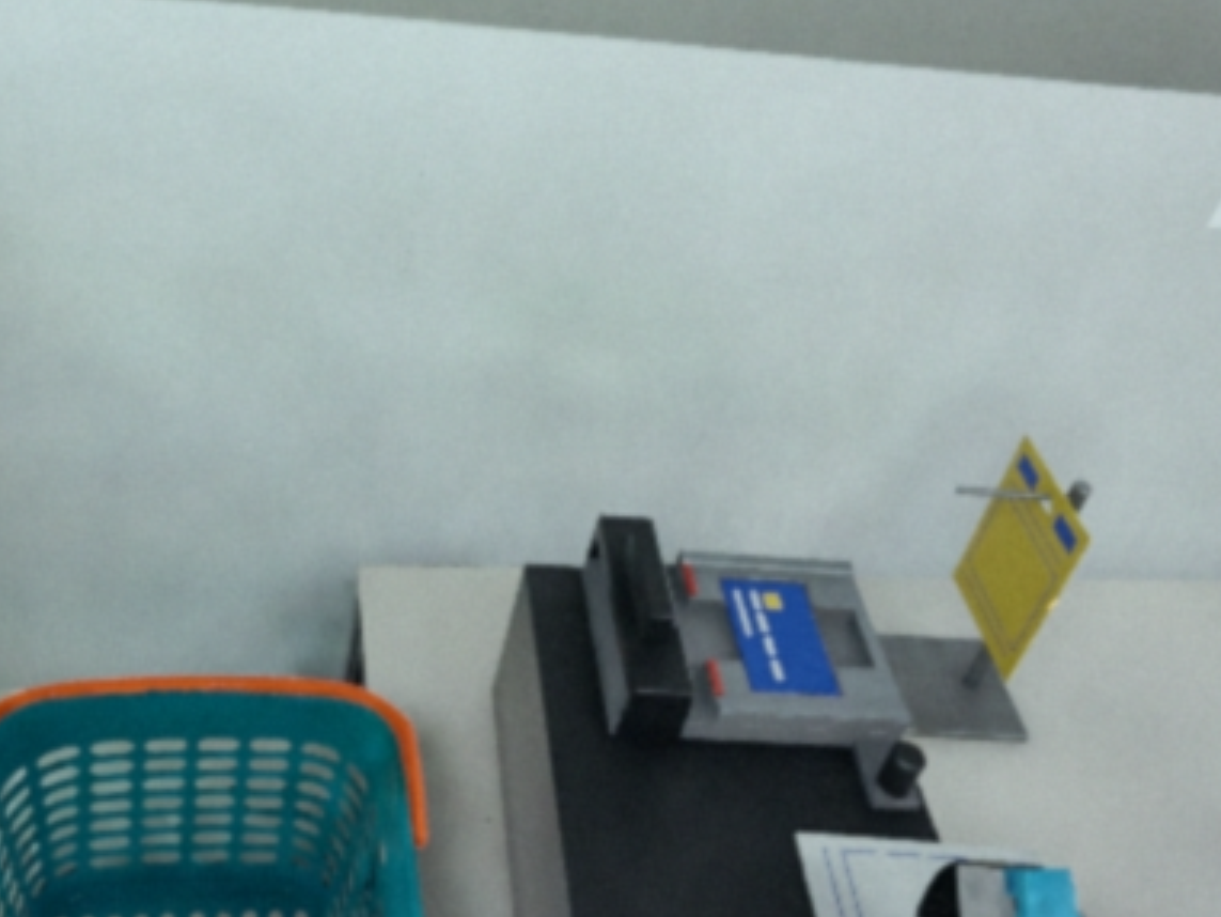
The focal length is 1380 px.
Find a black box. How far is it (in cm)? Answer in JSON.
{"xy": [636, 876], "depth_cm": 72.4}
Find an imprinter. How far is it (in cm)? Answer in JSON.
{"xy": [658, 630], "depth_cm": 78.5}
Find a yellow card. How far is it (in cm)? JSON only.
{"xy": [1036, 565], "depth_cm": 92.7}
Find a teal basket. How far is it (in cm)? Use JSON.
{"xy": [248, 713], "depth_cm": 89.3}
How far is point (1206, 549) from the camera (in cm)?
115.5
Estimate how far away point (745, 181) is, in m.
0.878
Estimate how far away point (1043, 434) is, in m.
1.047
